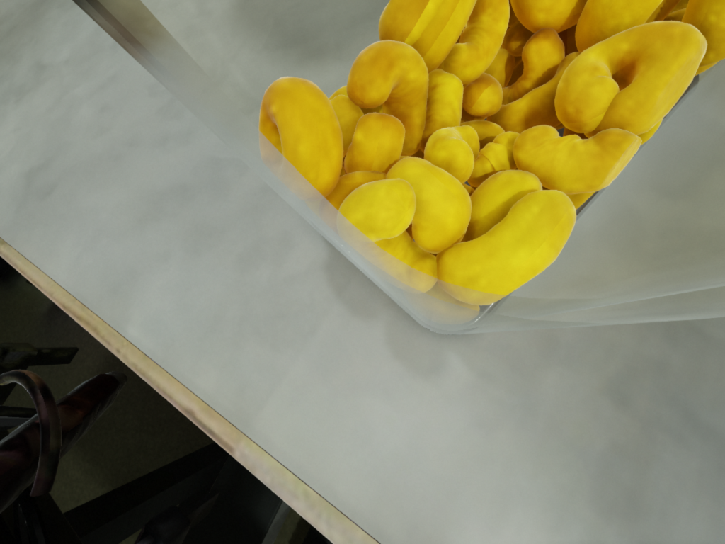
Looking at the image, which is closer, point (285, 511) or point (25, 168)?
point (25, 168)

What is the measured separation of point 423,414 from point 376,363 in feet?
0.077

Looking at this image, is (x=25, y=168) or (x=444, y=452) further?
(x=25, y=168)

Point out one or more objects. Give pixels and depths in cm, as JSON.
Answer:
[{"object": "puff", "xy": [619, 68], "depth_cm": 6.6}]

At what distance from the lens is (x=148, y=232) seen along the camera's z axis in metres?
0.142

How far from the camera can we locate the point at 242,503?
0.559 m

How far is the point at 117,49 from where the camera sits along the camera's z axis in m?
0.213

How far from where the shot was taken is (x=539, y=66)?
83 mm

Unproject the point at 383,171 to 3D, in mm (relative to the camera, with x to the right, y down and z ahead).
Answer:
(6, -31, 76)

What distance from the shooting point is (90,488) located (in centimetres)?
92.0

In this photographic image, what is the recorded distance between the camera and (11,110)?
0.227 meters

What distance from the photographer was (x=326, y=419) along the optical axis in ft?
0.305

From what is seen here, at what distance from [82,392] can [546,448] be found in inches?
11.91

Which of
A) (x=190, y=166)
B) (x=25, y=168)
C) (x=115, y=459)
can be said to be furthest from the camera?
(x=115, y=459)

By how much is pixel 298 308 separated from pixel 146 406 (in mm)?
1283

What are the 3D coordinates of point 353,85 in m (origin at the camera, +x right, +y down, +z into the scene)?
(-0.002, -0.051, 0.067)

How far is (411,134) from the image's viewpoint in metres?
0.084

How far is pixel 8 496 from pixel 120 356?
0.109 m
